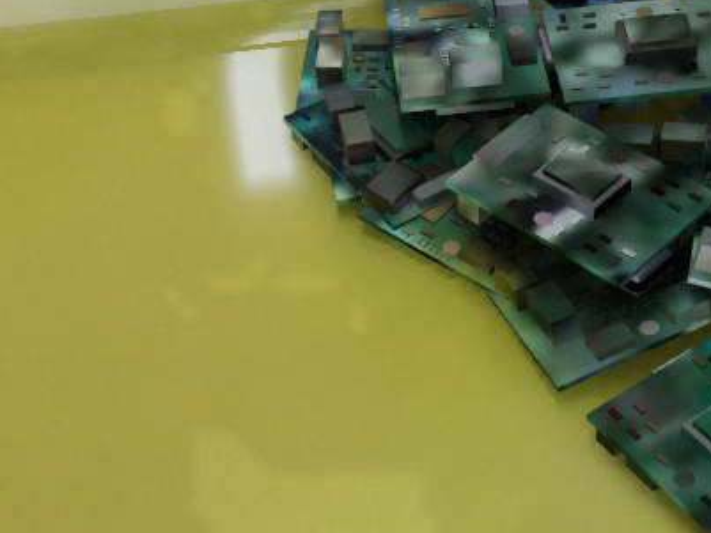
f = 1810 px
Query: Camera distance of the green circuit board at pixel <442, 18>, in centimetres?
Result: 29.0 cm
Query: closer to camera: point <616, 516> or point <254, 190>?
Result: point <616, 516>
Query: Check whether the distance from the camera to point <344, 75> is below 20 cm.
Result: no
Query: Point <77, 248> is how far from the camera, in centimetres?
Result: 28.0 cm
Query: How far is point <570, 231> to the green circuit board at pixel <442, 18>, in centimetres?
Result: 5.3 cm
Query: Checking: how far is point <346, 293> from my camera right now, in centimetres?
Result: 27.0 cm
